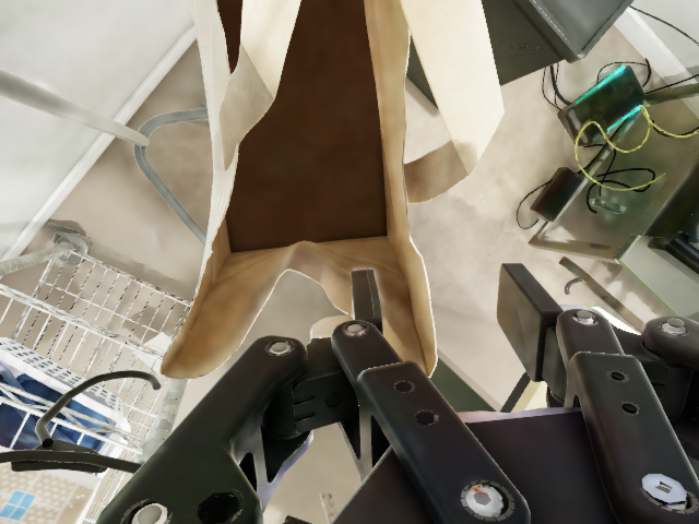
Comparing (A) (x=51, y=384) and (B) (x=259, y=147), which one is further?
(A) (x=51, y=384)

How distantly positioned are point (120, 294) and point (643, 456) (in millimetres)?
1594

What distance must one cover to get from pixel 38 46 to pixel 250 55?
2.803 feet

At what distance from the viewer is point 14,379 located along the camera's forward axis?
2.343 ft

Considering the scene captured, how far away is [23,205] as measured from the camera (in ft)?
4.02

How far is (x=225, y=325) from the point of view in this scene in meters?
0.27

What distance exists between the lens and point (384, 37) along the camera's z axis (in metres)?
0.23

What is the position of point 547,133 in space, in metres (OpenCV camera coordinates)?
(0.652, -0.422, 1.672)

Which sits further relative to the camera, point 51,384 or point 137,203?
point 137,203

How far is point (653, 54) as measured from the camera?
1.65 m

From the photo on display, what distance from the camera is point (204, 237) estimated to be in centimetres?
138.7

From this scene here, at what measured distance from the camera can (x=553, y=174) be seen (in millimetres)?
1696

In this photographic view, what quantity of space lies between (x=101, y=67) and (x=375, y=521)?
120.4cm

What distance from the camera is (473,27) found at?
5.49 inches

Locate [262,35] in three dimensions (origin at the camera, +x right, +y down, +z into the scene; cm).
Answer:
(-2.5, -6.6, 14.9)

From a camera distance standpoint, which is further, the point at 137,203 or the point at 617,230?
the point at 617,230

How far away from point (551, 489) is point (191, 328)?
0.825ft
